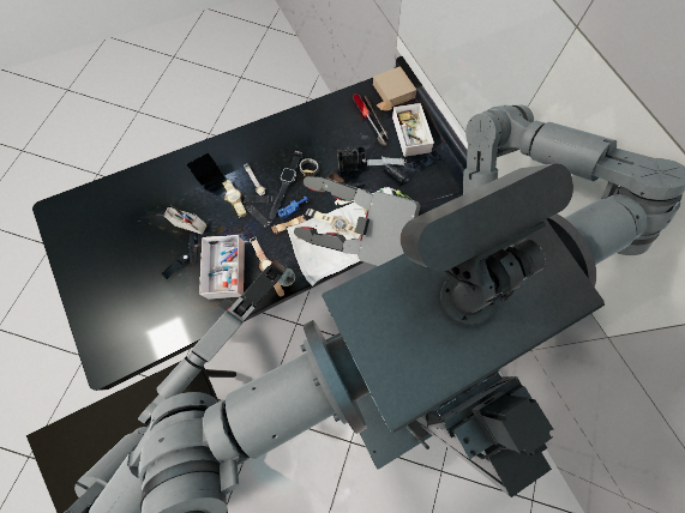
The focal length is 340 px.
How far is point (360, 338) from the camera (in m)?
0.408
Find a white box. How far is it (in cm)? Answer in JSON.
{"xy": [408, 150], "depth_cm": 114.2}
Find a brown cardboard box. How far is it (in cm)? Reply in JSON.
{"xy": [390, 80], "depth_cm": 120.9}
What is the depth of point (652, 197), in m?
0.543
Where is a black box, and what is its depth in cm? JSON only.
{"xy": [210, 175], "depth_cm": 104.5}
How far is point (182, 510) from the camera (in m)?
0.369
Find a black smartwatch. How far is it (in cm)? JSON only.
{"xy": [289, 171], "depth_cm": 110.6}
